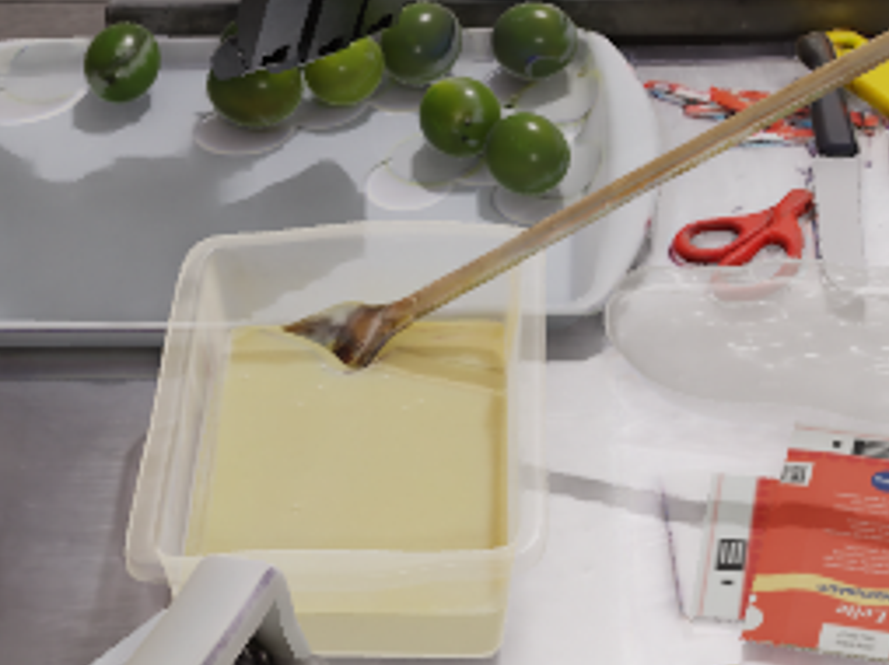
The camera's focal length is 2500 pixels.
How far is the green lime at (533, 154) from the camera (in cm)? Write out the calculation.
Physical size ≈ 5.1 cm
Opposite edges: (483, 154), (570, 154)
Size in the image = 570 - 483 = 87 px
Depth = focal length * physical size / size in the image = 2500 * 5.1 / 87 = 146.6 cm
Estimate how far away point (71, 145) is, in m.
1.543
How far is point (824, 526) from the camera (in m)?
1.197
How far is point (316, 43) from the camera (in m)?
1.432
